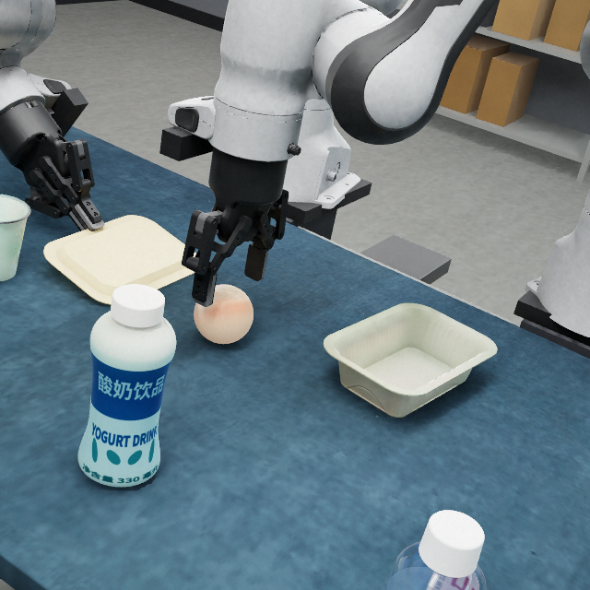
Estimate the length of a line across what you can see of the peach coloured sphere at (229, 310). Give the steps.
Physical size ≈ 6.2 cm
Edge pixels: (202, 334), (247, 296)
Size in the image = √((247 − 202)² + (334 − 296)²) = 59 px
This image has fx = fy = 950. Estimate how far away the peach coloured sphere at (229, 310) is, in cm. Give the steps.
Distance = focal length × physical size / size in the image = 950 × 6.2 / 59 = 99.8 cm
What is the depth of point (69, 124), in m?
1.228
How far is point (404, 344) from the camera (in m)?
1.086
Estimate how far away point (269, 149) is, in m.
0.897
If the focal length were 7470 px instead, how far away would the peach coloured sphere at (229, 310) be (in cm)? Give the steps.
Distance = focal length × physical size / size in the image = 7470 × 6.2 / 59 = 785.0 cm
